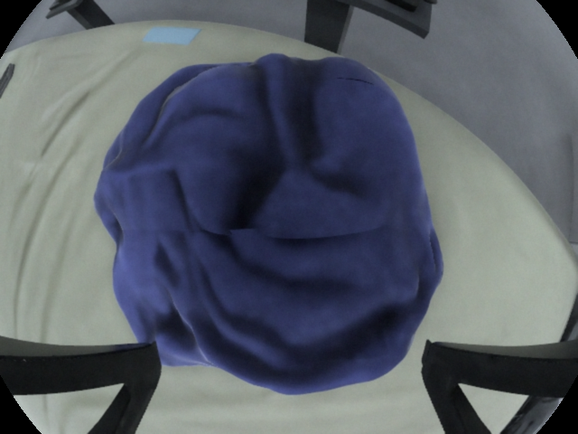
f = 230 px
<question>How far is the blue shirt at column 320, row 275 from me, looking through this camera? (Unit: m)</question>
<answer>The camera is 0.082 m from the blue shirt at column 320, row 275.</answer>
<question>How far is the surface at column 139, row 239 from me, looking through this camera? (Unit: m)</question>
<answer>The camera is 0.106 m from the surface at column 139, row 239.</answer>
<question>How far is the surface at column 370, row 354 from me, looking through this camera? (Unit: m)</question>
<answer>The camera is 0.085 m from the surface at column 370, row 354.</answer>
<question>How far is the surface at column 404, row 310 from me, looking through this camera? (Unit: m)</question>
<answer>The camera is 0.100 m from the surface at column 404, row 310.</answer>
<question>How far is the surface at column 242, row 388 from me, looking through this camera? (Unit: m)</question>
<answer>The camera is 0.152 m from the surface at column 242, row 388.</answer>
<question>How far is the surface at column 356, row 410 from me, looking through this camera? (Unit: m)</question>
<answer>The camera is 0.151 m from the surface at column 356, row 410.</answer>
